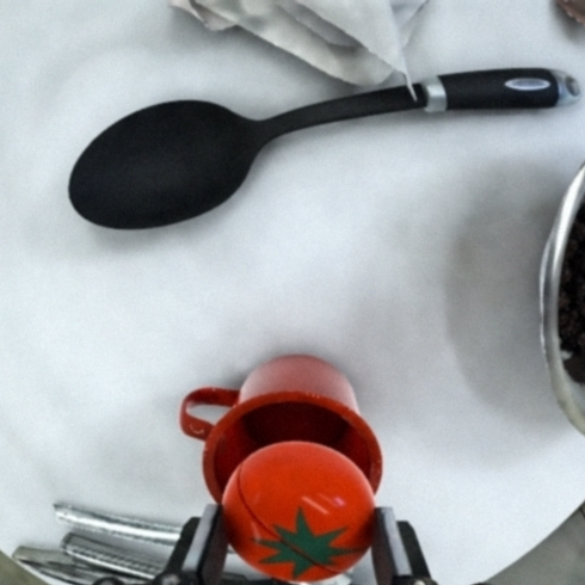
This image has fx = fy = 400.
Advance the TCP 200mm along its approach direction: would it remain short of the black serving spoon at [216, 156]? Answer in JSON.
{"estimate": false}
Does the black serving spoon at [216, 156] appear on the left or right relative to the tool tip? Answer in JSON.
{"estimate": "left"}
